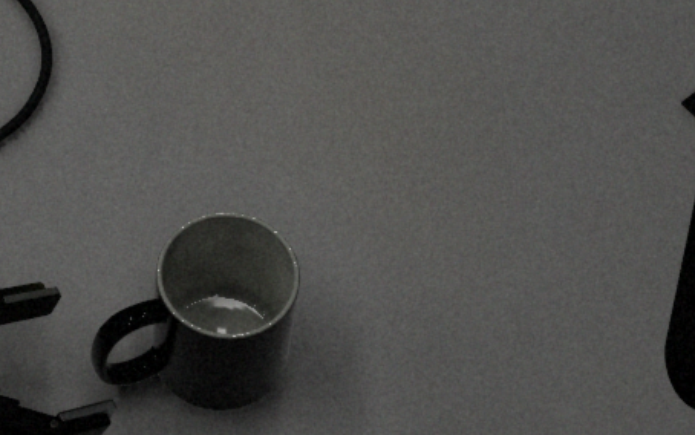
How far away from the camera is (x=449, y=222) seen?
129.6 centimetres

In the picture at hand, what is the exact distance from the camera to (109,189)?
1.282m

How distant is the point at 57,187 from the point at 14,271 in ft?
0.212

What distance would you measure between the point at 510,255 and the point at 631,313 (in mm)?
84

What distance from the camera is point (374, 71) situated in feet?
4.419

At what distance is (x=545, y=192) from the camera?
4.313 feet

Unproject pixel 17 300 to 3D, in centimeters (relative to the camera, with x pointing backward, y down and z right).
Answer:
(-115.9, 4.7, -18.7)

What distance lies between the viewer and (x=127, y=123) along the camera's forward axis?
1.307 m

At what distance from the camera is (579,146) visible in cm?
133.5

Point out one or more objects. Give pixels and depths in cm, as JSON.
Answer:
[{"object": "black mug", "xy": [242, 281], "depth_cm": 123.4}]

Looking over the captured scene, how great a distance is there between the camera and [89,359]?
1.223 meters

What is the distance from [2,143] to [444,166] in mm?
282

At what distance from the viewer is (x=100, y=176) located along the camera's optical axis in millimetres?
1286

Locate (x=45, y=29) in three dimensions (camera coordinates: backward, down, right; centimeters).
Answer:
(-132.6, -12.2, -19.6)
